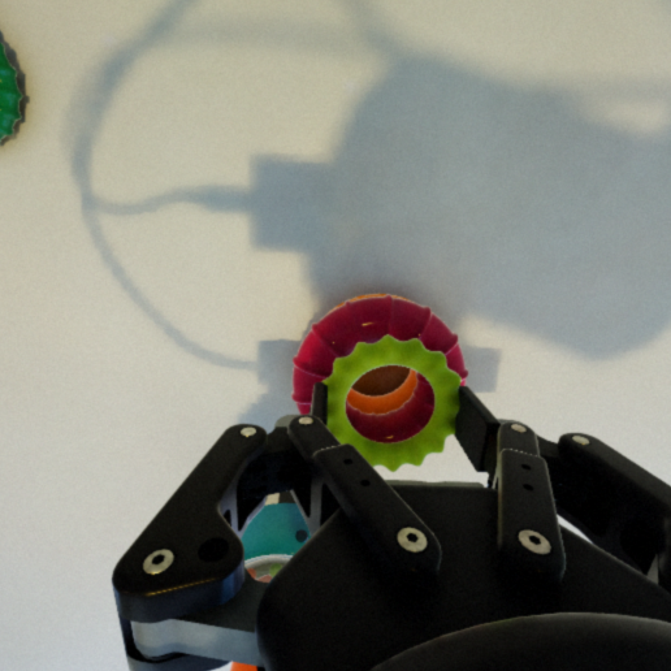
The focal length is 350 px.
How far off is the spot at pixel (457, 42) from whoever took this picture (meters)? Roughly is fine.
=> 0.18 meters
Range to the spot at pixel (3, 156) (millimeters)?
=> 192 millimeters
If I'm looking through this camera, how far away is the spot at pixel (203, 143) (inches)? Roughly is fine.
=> 8 inches
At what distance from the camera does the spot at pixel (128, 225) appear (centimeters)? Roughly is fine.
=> 20 centimeters
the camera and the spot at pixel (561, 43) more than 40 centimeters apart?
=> no
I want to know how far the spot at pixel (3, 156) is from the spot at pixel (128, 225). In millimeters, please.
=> 69 millimeters
